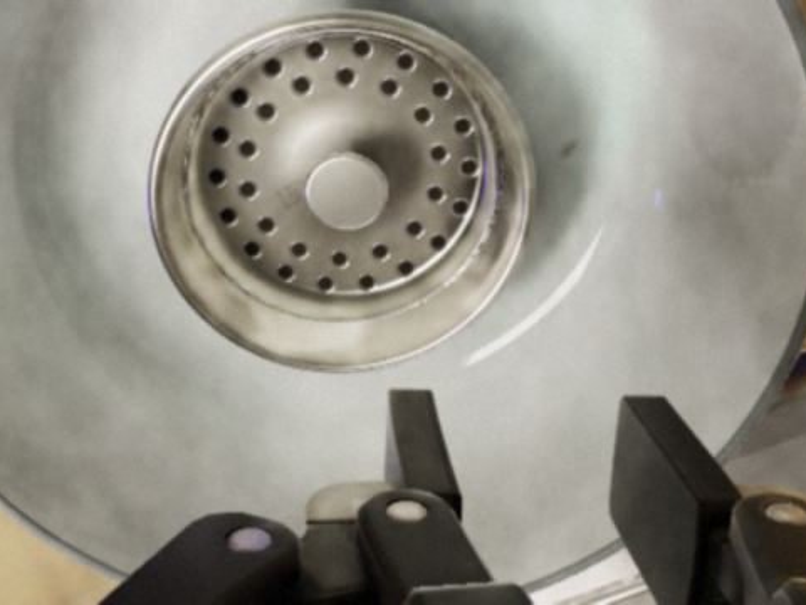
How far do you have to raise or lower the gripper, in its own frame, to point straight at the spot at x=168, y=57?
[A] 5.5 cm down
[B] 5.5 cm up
[B] 5.5 cm up

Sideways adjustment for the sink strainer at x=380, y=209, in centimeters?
1.8 cm left

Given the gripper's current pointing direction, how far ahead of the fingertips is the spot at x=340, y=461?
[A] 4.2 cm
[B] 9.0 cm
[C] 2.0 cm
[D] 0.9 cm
[B] 9.0 cm

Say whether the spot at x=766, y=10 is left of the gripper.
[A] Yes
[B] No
[B] No

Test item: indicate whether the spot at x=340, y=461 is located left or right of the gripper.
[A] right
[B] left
[B] left

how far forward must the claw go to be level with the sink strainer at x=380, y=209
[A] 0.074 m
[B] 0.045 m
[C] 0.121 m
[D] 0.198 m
[A] 0.074 m

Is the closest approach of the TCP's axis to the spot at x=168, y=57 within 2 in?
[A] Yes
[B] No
[B] No

